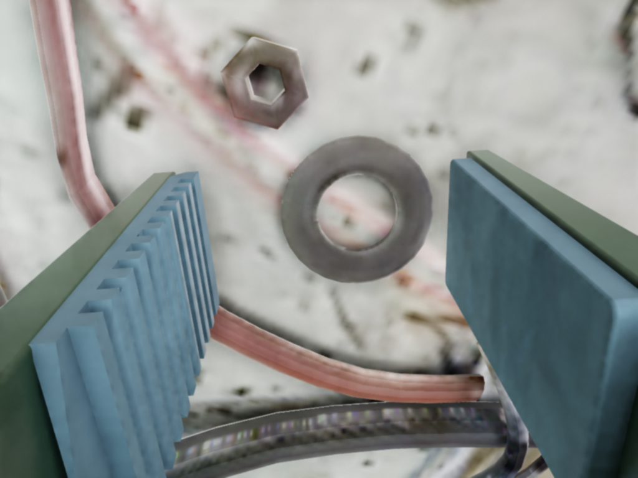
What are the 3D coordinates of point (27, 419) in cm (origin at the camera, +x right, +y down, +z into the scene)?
(-2.1, 1.3, 3.6)

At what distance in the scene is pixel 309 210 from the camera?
96 mm

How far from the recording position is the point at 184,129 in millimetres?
92

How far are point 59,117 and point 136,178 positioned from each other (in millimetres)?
19

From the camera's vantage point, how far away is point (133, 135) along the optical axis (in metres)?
0.092

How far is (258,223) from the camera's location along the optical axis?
0.099m

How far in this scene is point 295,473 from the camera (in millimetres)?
126

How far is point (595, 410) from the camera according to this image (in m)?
0.042

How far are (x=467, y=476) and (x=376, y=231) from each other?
0.238ft

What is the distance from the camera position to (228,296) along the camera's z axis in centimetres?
10.5

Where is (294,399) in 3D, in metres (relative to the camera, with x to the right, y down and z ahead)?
(-0.006, 0.037, 0.117)

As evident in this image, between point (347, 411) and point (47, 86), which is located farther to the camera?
point (347, 411)

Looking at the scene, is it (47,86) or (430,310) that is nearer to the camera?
(47,86)

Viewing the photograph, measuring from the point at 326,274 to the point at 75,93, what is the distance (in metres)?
0.055

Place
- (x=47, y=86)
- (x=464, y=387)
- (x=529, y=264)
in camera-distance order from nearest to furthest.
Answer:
1. (x=529, y=264)
2. (x=47, y=86)
3. (x=464, y=387)

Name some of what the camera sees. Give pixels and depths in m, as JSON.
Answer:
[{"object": "hex nut", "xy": [247, 111], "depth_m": 0.084}, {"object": "steel washer", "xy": [410, 231], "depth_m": 0.098}, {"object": "reddish hose", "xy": [236, 337], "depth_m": 0.101}]

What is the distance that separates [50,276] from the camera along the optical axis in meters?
0.047
